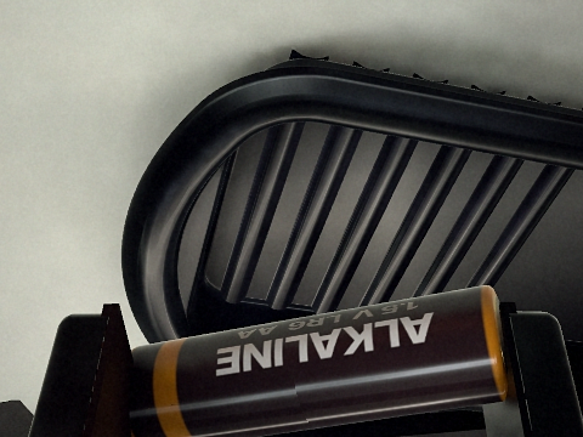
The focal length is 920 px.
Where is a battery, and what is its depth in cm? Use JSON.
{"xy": [380, 380], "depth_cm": 10.9}
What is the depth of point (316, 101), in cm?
22.7
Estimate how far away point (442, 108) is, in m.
0.232
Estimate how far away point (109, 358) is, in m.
0.107
